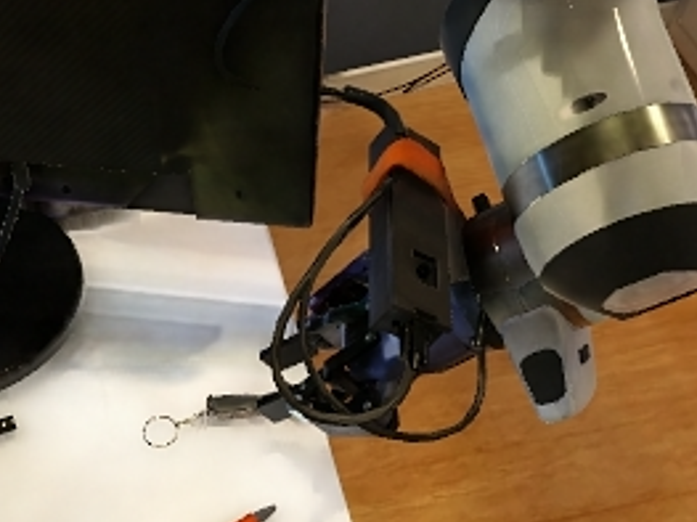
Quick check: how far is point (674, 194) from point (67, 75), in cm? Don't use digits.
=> thirty-three centimetres
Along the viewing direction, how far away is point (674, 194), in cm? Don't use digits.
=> forty-one centimetres
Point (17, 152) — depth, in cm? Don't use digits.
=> fifty-eight centimetres
